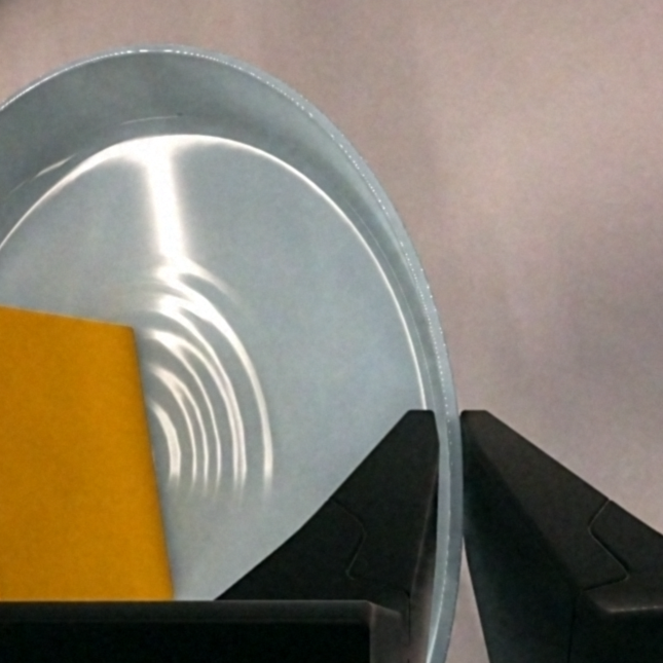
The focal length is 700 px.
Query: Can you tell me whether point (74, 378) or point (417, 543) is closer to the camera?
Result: point (417, 543)
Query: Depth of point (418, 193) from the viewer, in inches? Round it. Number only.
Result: 10
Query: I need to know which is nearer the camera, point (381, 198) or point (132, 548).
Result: point (381, 198)
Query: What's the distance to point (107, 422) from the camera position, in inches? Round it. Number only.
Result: 6
